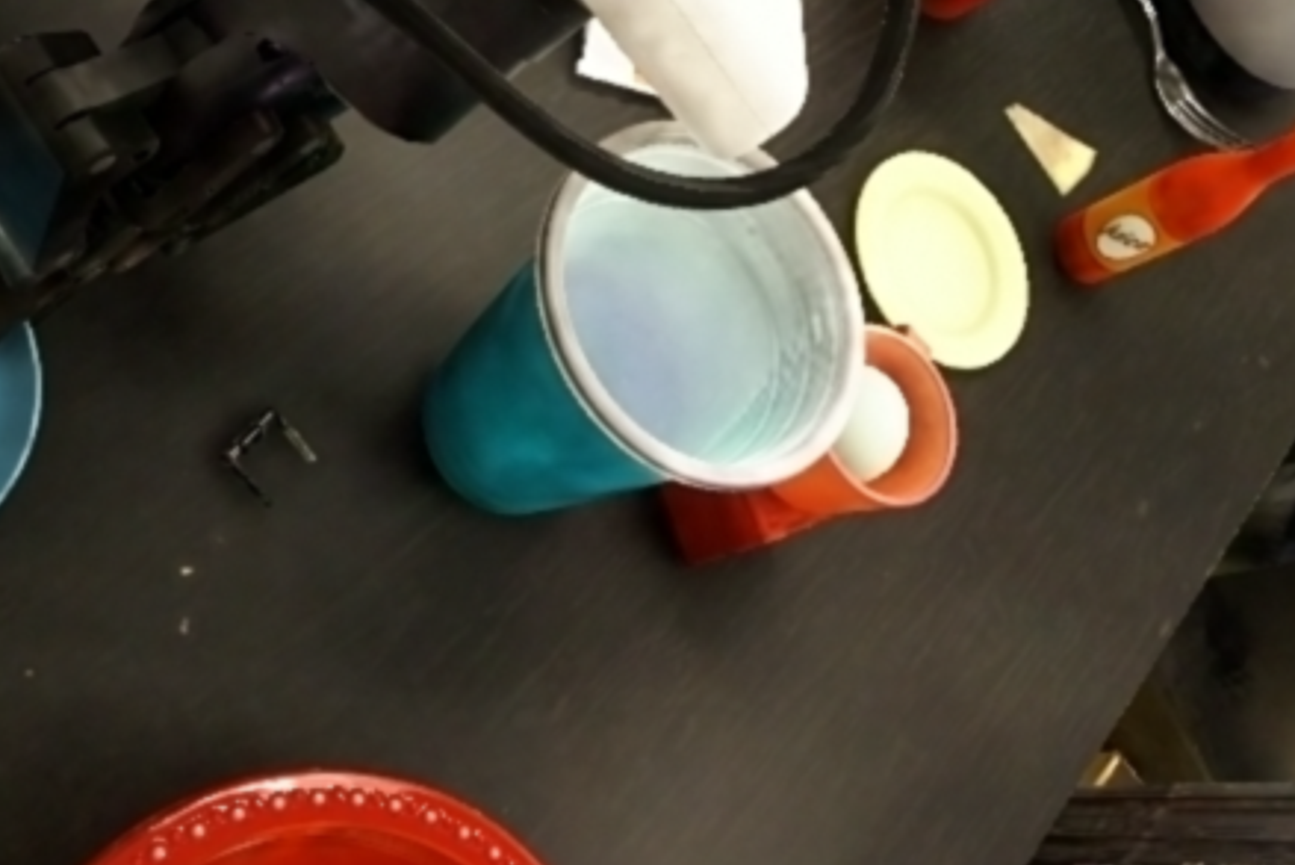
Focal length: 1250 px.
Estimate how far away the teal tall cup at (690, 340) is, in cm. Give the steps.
Real size: about 11.7 cm
Edge pixels: (457, 340), (864, 340)
Size in pixels = 864 - 457 = 407 px
Depth = focal length * real size / size in pixels = 1250 * 11.7 / 407 = 35.9 cm
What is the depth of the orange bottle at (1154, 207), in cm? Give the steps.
Real size: about 3.2 cm
Edge pixels: (1142, 180), (1172, 247)
Size in pixels = sqrt((1172 - 1142)^2 + (247 - 180)^2) = 73 px
Depth = focal length * real size / size in pixels = 1250 * 3.2 / 73 = 54.8 cm
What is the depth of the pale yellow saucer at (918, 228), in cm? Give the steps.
Real size: about 9.6 cm
Edge pixels: (890, 159), (992, 362)
Size in pixels = sqrt((992 - 890)^2 + (362 - 159)^2) = 227 px
Depth = focal length * real size / size in pixels = 1250 * 9.6 / 227 = 52.9 cm
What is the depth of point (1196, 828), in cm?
51.5
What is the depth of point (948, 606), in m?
0.504
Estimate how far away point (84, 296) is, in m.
0.375
